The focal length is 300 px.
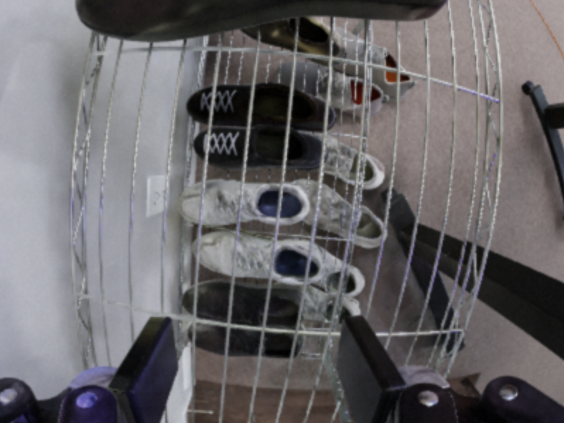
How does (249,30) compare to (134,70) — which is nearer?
(134,70)

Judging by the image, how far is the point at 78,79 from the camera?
0.243m

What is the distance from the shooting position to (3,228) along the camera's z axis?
6.49 inches

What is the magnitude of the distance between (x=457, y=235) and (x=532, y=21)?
3.345ft

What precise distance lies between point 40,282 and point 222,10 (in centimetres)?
29.1

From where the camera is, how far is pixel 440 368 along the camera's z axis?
3.070ft

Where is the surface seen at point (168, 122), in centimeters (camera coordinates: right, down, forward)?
(-23.1, -18.3, 56.0)

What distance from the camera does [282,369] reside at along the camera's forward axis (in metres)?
0.892

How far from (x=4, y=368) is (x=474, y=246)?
46.6 centimetres

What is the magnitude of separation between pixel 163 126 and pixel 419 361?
3.616ft

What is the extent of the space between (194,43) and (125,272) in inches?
22.74

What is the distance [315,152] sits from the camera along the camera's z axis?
56.2 cm

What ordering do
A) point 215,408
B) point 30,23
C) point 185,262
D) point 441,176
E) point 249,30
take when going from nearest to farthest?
1. point 30,23
2. point 249,30
3. point 185,262
4. point 441,176
5. point 215,408

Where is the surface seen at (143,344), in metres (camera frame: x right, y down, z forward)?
(-0.036, 0.036, 0.068)

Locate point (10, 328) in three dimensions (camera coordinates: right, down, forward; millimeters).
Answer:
(-232, 107, 166)

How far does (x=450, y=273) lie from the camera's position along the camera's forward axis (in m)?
0.573

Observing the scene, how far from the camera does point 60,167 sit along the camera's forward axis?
0.239m

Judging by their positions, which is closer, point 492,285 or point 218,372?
point 492,285

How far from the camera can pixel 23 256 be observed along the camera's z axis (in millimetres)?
191

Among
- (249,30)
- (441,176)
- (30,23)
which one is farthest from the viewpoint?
(441,176)

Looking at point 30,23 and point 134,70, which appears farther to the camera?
point 134,70

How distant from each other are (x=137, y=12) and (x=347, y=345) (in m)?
0.227

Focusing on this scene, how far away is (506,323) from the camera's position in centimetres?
93.3
